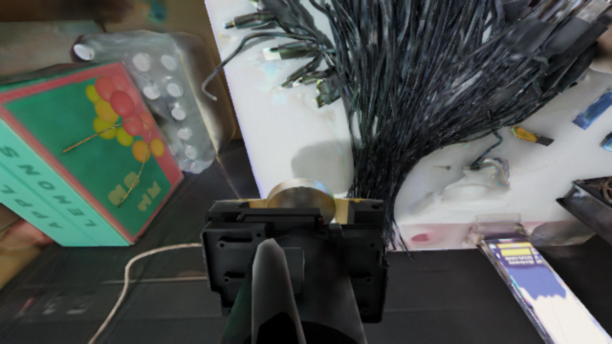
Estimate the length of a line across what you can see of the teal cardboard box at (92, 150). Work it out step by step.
Physical size: about 37.2 cm
Edges: (90, 62), (95, 245)
Size in the image = sqrt((95 - 90)^2 + (245 - 62)^2) = 183 px
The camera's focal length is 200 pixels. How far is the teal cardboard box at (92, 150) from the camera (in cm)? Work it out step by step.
Distance = focal length * physical size / size in the image = 200 * 37.2 / 183 = 40.7 cm
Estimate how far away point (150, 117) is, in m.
0.505
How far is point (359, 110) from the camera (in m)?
0.190
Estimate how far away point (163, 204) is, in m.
0.533
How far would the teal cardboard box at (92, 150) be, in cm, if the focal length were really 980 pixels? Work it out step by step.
Distance = focal length * physical size / size in the image = 980 * 37.2 / 183 = 199.2 cm
